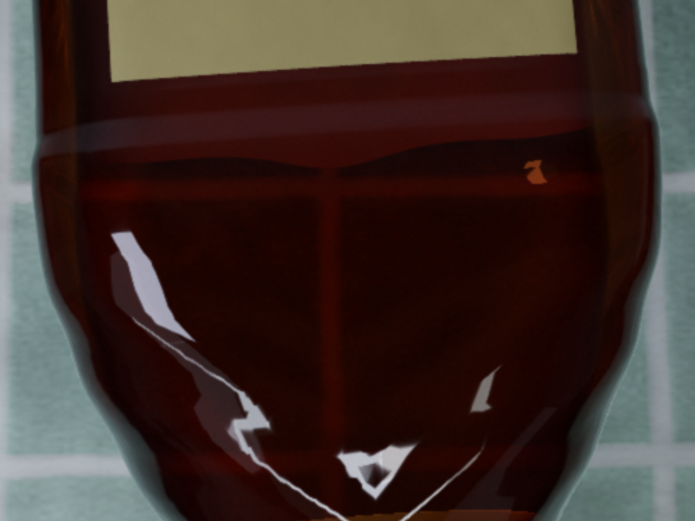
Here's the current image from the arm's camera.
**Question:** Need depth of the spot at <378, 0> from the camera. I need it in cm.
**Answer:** Somewhere near 18.2cm.

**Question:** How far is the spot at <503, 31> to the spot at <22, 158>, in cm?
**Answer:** approx 8.7cm

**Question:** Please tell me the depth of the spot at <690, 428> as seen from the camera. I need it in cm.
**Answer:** It's roughly 23.8cm from the lens.

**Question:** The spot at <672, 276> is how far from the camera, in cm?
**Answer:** Looks like 24.0cm.

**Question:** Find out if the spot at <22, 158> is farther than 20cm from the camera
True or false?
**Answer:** true

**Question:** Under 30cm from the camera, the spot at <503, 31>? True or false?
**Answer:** true

